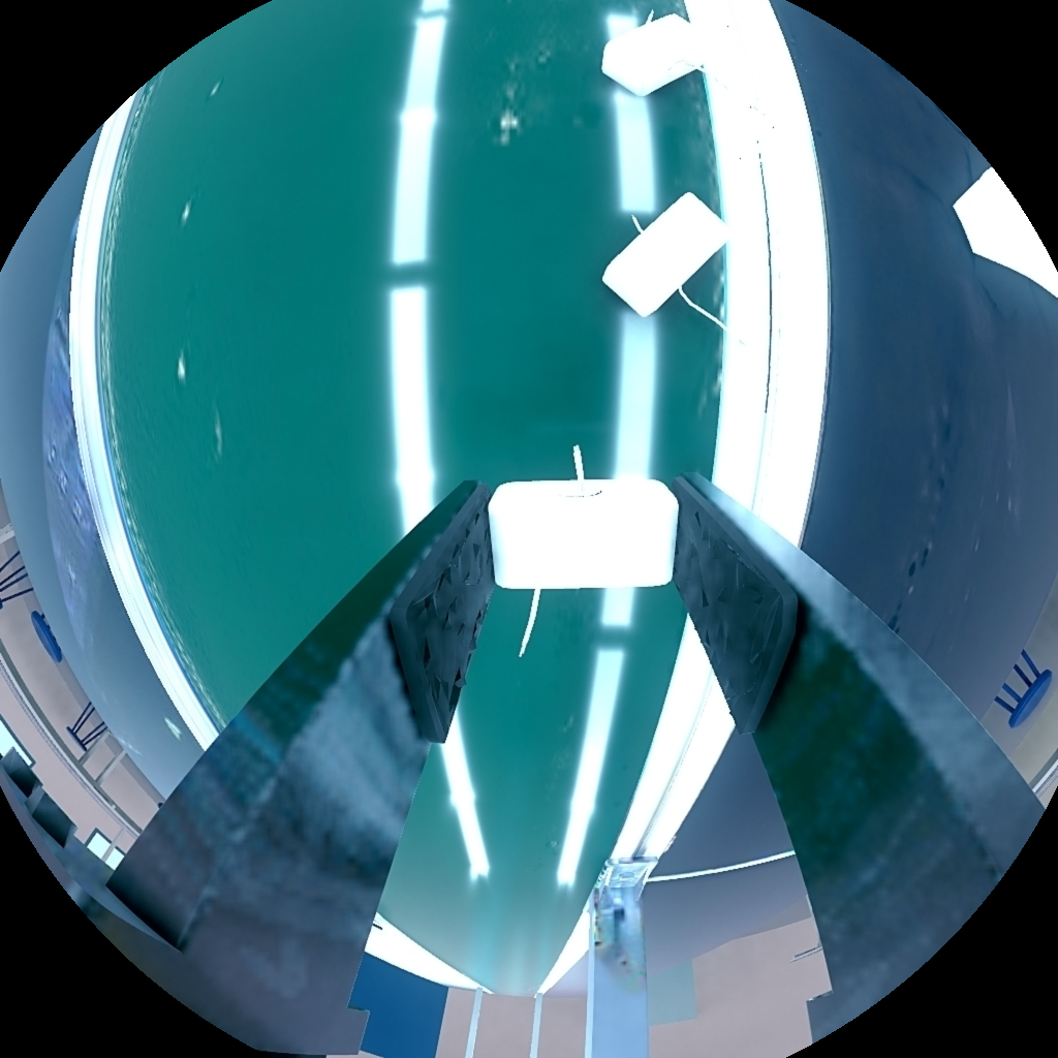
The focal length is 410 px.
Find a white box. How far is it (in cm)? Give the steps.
Position in the image: (550, 541)
Endpoints: (495, 577), (669, 490)
Size in pixels = √((669 - 495)² + (577 - 490)²) = 195 px
True size ≈ 4.1 cm
Depth = focal length · true size / size in pixels = 410 · 4.1 / 195 = 8.6 cm
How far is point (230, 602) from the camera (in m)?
0.176
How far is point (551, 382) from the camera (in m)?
0.126
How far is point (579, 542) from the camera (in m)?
0.079
